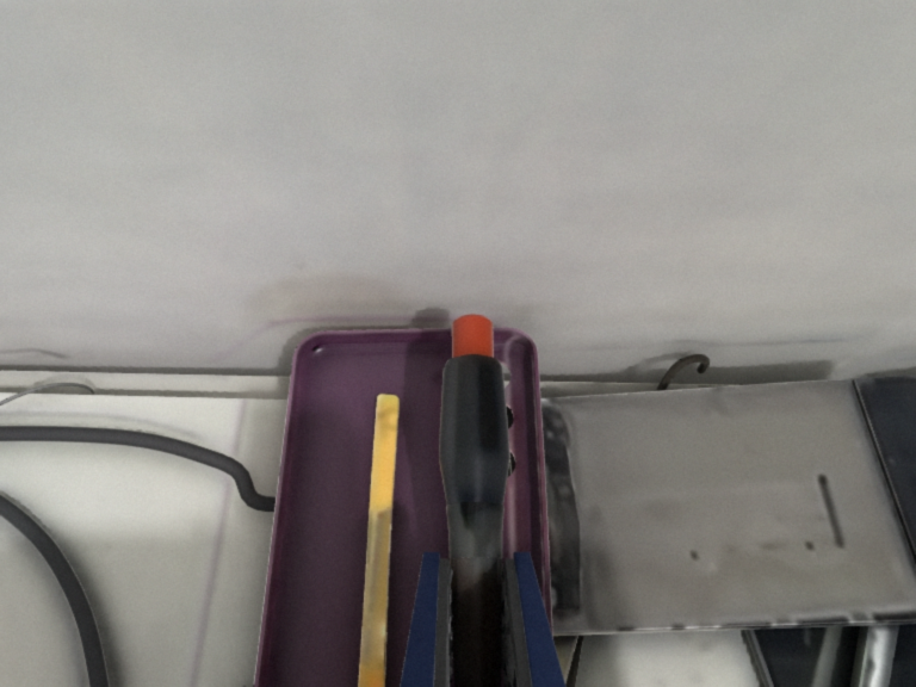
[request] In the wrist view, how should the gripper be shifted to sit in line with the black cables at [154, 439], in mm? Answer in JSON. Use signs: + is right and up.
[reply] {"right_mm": -98, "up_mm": 14}
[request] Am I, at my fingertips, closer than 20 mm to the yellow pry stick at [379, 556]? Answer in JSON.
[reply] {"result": false}
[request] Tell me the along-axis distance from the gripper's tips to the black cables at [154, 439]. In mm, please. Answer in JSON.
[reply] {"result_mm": 62}
